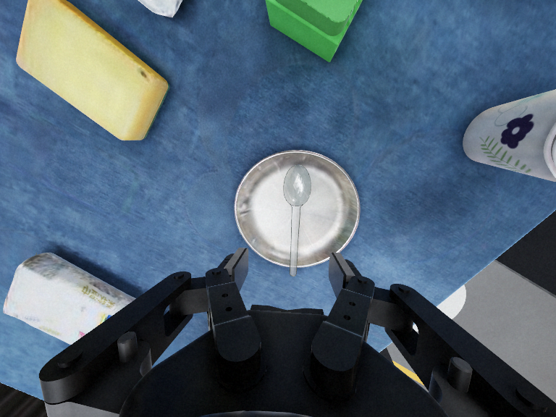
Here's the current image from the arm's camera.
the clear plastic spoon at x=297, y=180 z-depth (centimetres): 21.4
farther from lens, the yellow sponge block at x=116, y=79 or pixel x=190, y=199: pixel x=190, y=199
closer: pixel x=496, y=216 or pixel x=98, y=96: pixel x=98, y=96
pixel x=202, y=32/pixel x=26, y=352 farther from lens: pixel x=26, y=352
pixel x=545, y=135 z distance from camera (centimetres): 12.0
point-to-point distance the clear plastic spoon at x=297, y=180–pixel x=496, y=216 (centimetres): 22.3
